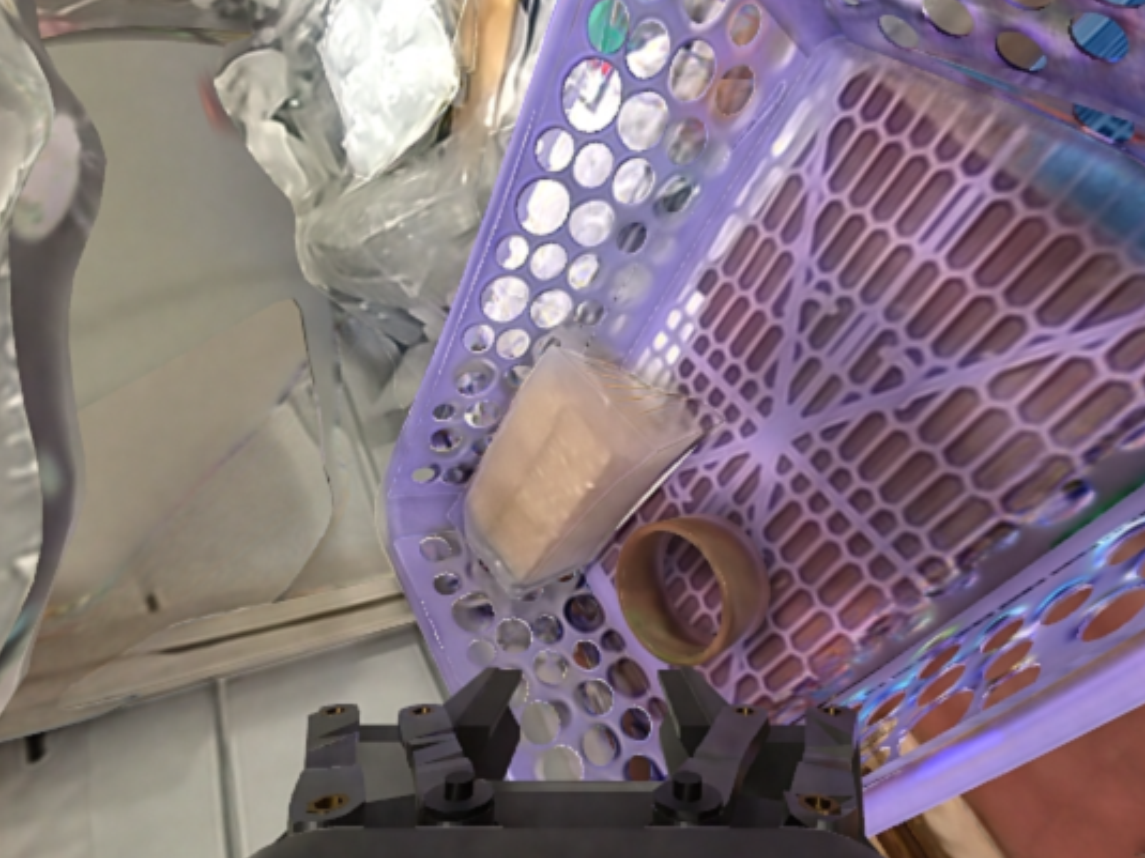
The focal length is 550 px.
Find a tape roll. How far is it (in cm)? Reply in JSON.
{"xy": [643, 555], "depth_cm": 36.5}
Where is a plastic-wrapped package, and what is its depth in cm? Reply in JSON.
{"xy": [593, 418], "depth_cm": 33.8}
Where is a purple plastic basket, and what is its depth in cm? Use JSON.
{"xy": [889, 478], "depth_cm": 28.4}
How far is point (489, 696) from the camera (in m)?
0.16
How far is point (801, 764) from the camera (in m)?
0.10
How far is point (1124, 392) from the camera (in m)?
0.22
